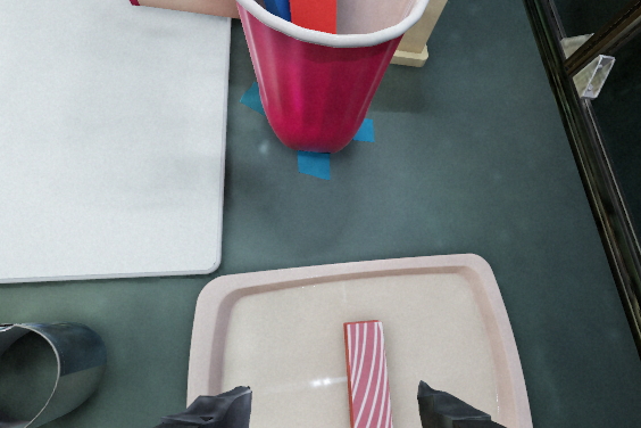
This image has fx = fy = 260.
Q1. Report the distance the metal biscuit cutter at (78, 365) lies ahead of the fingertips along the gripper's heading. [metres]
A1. 0.03 metres.

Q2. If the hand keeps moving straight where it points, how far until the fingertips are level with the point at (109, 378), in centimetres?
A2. 5 centimetres.

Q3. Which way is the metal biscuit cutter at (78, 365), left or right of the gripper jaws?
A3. Left.

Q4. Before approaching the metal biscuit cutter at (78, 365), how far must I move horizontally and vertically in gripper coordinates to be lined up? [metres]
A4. Move 0.13 metres to the left and 0.01 metres down.

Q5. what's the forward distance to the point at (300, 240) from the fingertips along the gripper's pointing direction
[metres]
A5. 0.10 metres.

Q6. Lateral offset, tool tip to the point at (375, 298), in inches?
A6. Right by 1 inch.

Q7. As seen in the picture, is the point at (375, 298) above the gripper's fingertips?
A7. Yes.

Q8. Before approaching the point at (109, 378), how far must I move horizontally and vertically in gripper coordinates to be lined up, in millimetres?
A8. To line the gripper up with the point at (109, 378) in its own frame, it should move 133 millimetres to the left and 30 millimetres down.

